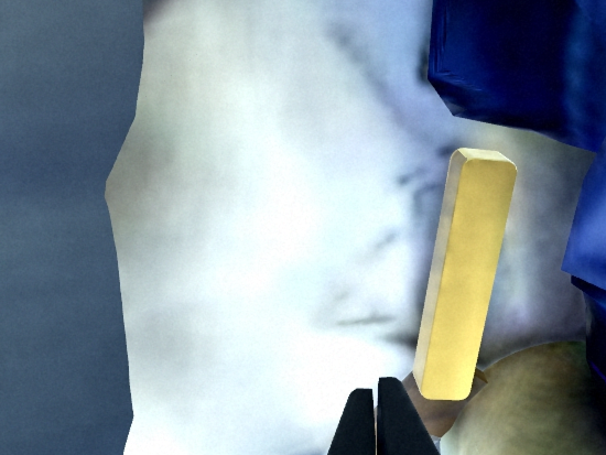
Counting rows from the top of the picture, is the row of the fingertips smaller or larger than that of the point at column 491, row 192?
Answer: larger
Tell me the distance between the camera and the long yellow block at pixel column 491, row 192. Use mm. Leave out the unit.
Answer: 206
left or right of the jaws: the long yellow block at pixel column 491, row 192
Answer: right
